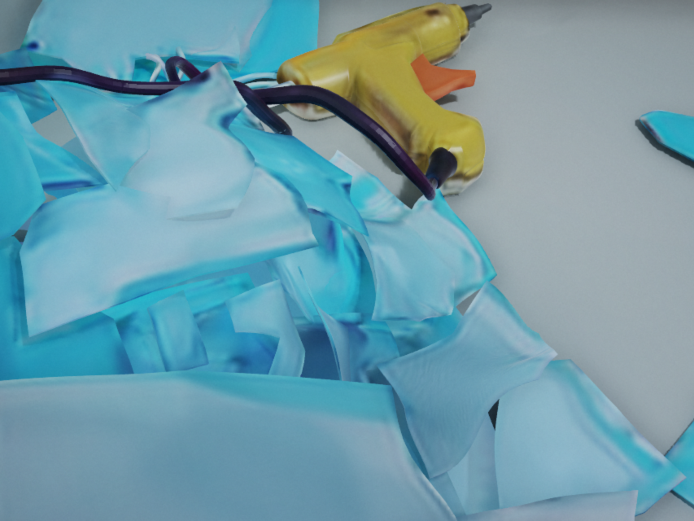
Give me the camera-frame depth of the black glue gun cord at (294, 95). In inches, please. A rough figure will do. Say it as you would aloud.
twelve inches

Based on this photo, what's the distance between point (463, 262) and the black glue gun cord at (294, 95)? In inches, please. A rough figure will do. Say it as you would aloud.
three inches

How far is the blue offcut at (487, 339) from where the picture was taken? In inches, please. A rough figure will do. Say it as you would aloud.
ten inches

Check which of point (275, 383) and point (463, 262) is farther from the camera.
point (463, 262)

